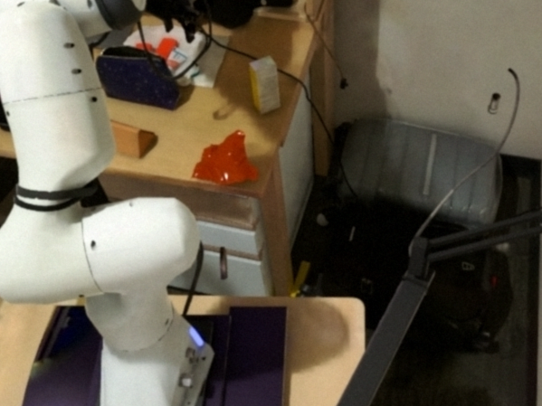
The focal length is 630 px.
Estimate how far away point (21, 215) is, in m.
0.734
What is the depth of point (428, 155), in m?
2.104
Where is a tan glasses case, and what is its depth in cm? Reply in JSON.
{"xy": [139, 144], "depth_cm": 136.3}
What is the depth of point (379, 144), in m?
2.121
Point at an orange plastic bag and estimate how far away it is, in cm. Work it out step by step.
Position in the image: (232, 155)
Edge pixels: (191, 174), (246, 155)
Size in the image = √((246 - 191)² + (174 - 155)²) = 58 px
True size ≈ 12.6 cm
Depth = focal length · true size / size in the image = 630 · 12.6 / 58 = 136.9 cm
